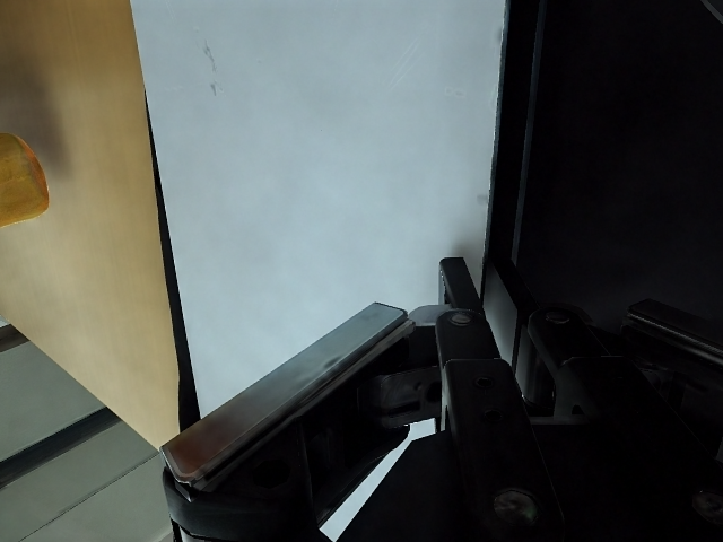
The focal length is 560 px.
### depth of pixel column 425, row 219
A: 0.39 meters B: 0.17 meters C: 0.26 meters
B

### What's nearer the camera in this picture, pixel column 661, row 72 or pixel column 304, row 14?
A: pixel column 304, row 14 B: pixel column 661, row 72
B

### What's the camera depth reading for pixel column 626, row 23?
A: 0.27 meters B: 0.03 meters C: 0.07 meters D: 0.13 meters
D

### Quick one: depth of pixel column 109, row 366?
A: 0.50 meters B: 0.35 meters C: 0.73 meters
A

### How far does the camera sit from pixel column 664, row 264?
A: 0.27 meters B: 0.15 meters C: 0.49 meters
B

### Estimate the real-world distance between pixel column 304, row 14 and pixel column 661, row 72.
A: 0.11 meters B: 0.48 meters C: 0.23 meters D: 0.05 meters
A

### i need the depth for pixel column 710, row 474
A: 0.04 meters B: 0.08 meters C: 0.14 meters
B

